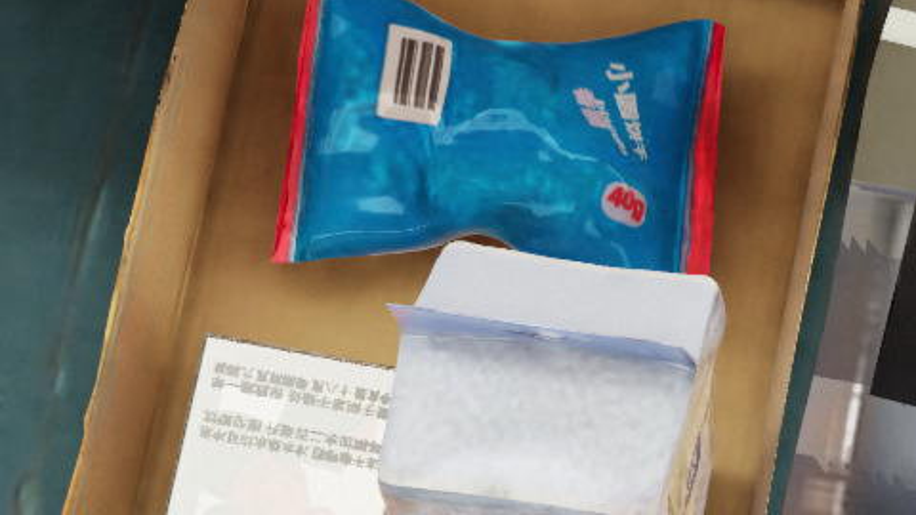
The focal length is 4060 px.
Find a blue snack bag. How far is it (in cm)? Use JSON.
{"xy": [560, 185], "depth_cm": 159.9}
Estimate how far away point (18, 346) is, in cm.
163.5
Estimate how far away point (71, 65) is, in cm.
167.3
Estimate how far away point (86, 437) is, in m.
1.509
